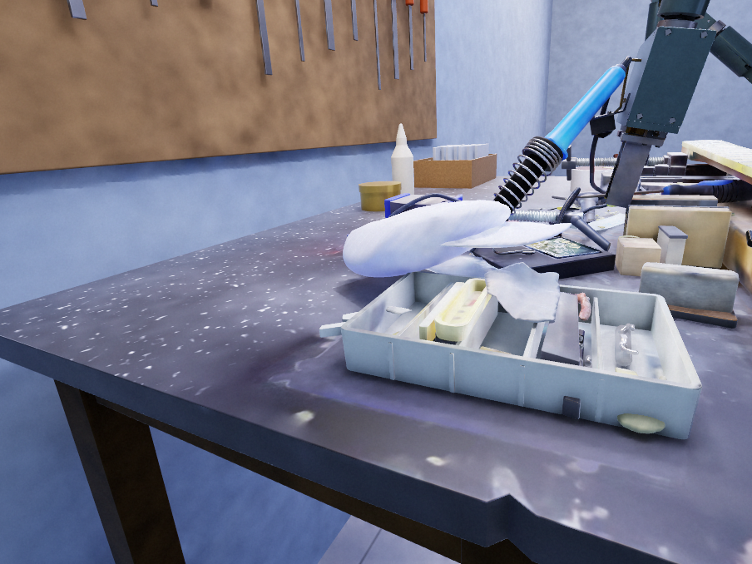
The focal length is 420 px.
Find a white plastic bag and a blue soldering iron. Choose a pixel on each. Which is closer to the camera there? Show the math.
White plastic bag: at (423, 248), depth ≈ 32.1 cm
Blue soldering iron: at (601, 86), depth ≈ 39.9 cm
Depths: 32.1 < 39.9
Answer: white plastic bag
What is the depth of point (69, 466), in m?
0.496
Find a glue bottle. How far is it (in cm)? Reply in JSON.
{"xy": [405, 164], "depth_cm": 91.3}
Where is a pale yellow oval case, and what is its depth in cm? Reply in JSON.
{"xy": [460, 316], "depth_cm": 26.4}
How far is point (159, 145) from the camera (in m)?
0.538
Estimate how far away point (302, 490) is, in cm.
28.7
